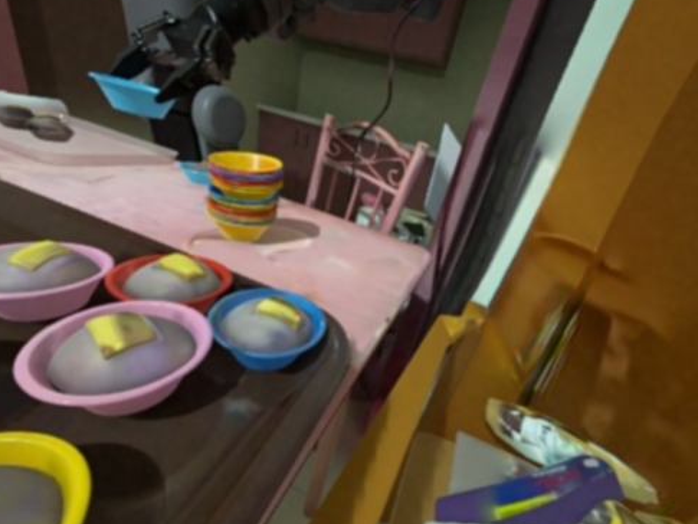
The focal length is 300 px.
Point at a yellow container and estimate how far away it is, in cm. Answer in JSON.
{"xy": [245, 160], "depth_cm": 36.9}
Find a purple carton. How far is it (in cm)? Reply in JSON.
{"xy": [563, 503], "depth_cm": 41.9}
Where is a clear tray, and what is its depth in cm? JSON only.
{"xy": [82, 144], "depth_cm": 57.5}
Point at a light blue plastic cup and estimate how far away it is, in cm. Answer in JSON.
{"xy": [118, 98], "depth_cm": 30.6}
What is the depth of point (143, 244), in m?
0.264
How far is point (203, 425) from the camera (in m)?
0.159
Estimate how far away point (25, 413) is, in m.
0.144
